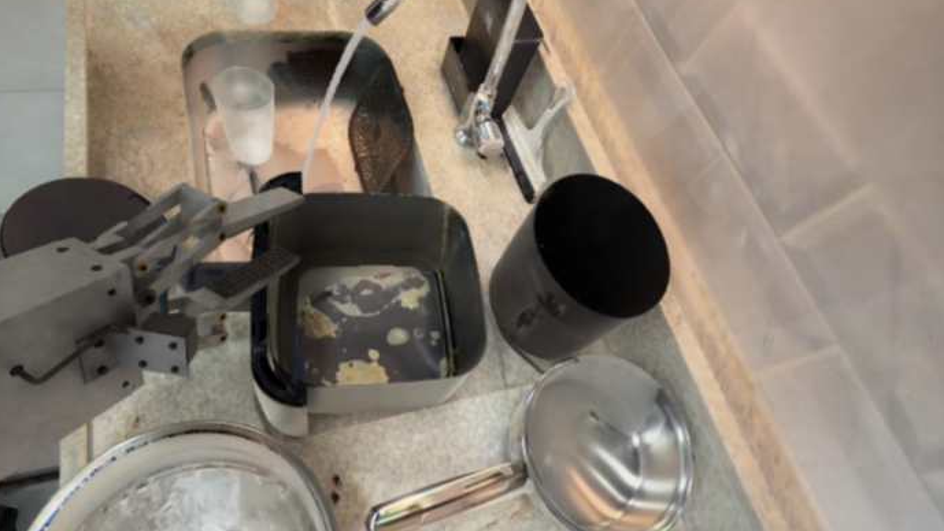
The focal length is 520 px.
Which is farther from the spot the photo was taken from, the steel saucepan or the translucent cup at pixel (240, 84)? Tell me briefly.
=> The translucent cup lies farther out.
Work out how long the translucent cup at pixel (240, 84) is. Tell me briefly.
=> 14.4 cm, roughly.
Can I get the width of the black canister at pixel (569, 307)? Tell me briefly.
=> I'd estimate 19.9 cm.
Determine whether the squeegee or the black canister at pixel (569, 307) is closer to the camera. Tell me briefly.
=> The black canister is in front.
